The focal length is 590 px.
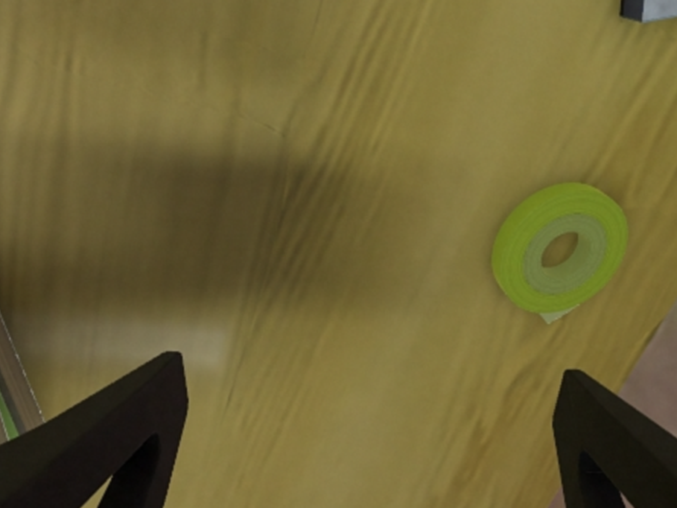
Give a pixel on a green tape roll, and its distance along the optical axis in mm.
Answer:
(545, 210), 267 mm

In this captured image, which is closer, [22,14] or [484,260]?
[22,14]

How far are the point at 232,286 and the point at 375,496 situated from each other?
0.173m

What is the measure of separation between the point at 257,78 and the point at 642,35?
16.5 cm

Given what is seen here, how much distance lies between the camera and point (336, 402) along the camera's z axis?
315 millimetres

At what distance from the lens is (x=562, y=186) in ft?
0.888

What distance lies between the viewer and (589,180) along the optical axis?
10.86 inches

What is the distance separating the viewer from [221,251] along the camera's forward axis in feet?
0.847

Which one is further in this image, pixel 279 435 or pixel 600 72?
pixel 279 435

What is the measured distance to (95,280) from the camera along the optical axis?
25.4 centimetres

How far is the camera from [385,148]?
0.815 feet

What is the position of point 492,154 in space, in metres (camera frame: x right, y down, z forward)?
(0.069, -0.045, 0.259)

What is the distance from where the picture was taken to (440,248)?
0.279 meters

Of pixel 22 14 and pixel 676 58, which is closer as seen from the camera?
pixel 22 14

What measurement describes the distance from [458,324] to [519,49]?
139 mm

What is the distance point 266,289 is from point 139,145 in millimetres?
83

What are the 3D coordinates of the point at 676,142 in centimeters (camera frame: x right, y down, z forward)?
(16.4, -5.4, 27.4)

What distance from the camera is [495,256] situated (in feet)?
0.927
